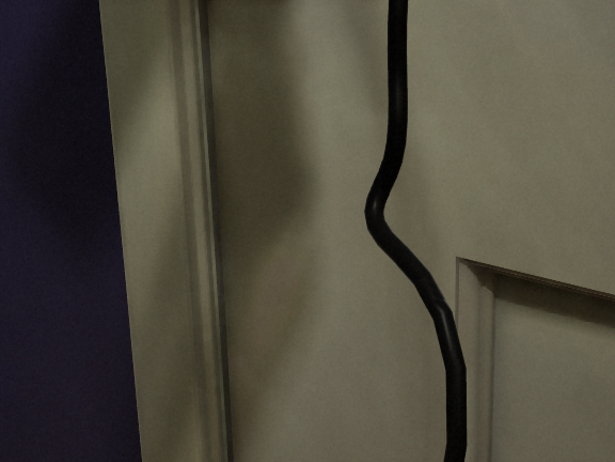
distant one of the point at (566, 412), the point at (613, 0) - the point at (566, 412)
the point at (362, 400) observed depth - 1069 mm
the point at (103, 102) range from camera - 1047 mm
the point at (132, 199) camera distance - 1042 mm
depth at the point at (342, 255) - 1027 mm
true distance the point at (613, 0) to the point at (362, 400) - 274 mm
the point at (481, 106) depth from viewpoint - 947 mm
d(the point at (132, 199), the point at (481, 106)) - 193 mm
